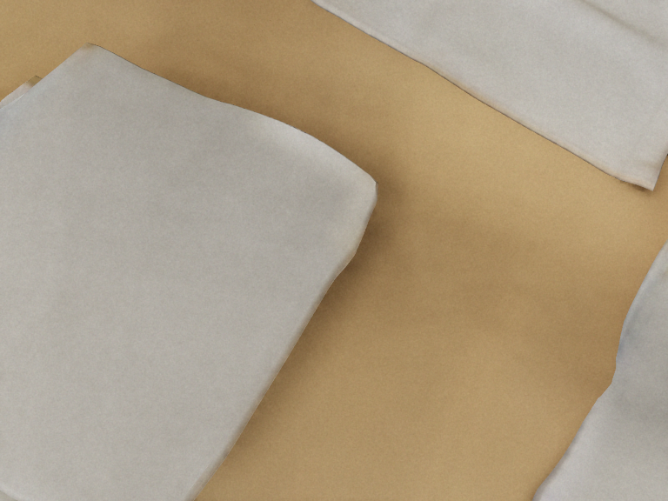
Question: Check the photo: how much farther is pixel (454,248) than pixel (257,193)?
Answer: 0.067m.

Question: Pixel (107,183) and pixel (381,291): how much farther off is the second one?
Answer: 0.051m.

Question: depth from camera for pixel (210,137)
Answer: 0.243m.

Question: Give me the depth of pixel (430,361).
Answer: 0.269m.

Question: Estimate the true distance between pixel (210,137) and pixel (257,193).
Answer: 0.034m.

